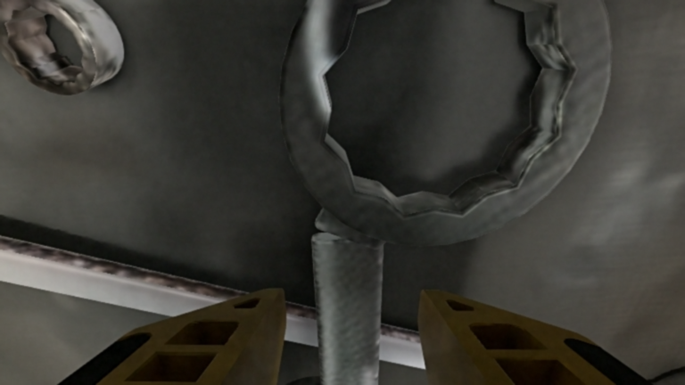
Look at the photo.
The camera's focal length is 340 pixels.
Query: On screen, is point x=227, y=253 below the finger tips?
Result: No.
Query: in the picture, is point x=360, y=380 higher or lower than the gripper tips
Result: Lower.
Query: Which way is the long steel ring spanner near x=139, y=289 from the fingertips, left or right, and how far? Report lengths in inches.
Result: Left by 2.6 in.
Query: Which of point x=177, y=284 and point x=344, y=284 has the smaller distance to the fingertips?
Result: Point x=344, y=284.
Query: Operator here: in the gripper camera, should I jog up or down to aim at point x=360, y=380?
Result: Down.
